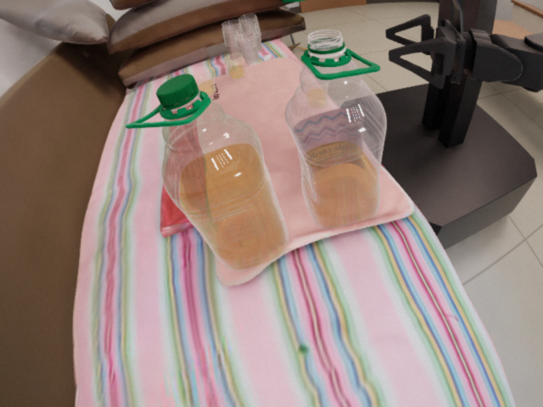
[request] Which of the two, the clear bottle at (208, 140) or the filled cup at (237, 73), is further from the camera?
[reply] The filled cup
[request] From the camera, how far is the surface at (32, 56)?
[reply] Around 713 mm
[request] What's the z-distance of the surface at (143, 365) from the camera?
[reply] Around 344 mm
[request] Which is the closer of the two, the surface at (120, 225) or the surface at (235, 7)?
[reply] The surface at (120, 225)
[request] From the camera's viewpoint, is the surface at (461, 117) closer in than the surface at (444, 361)? Answer yes or no.
[reply] No
[request] Roughly how far is the clear bottle at (208, 140) from the filled cup at (237, 73) in the actual scene?
[reply] Around 649 mm
